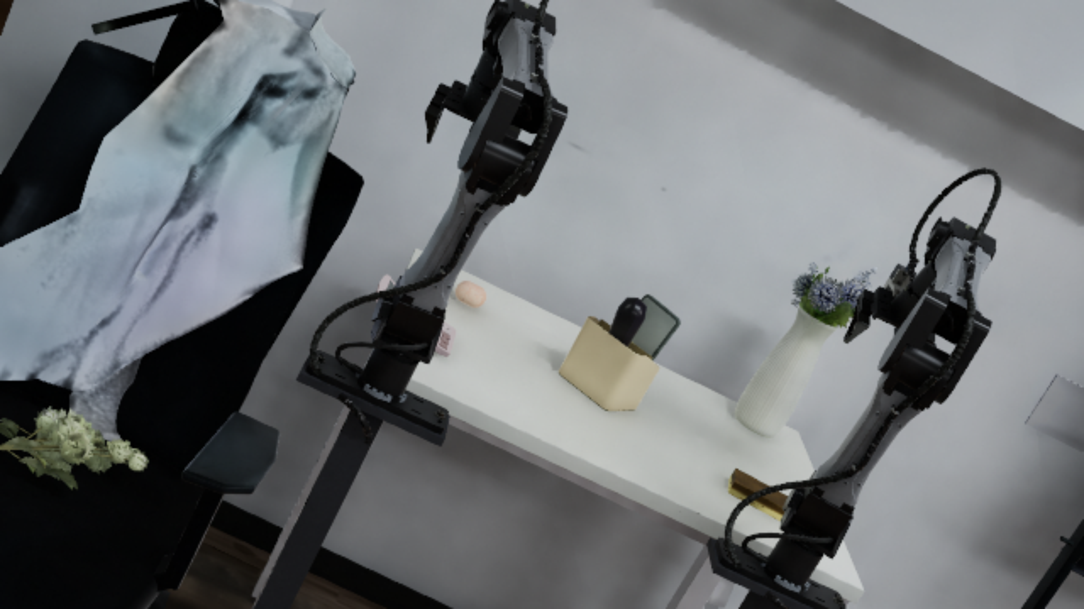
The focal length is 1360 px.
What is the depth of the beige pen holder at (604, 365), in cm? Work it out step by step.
Actual size ~ 14.5 cm
Opposite edges: (574, 342), (643, 395)
Size in the image = sqrt((643 - 574)**2 + (395 - 342)**2) = 87 px
Depth = focal length * actual size / size in the image = 1360 * 14.5 / 87 = 226.7 cm
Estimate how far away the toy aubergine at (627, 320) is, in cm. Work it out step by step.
Actual size ~ 7.3 cm
Opposite edges: (618, 339), (638, 299)
Size in the image = sqrt((638 - 618)**2 + (339 - 299)**2) = 45 px
Depth = focal length * actual size / size in the image = 1360 * 7.3 / 45 = 220.6 cm
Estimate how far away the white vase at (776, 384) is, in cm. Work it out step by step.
Actual size ~ 23.6 cm
Opposite edges: (752, 431), (812, 317)
Size in the image = sqrt((812 - 752)**2 + (431 - 317)**2) = 129 px
Depth = focal length * actual size / size in the image = 1360 * 23.6 / 129 = 248.8 cm
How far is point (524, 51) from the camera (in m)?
1.729
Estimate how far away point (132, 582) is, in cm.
173.2
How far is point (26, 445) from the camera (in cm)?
183.1
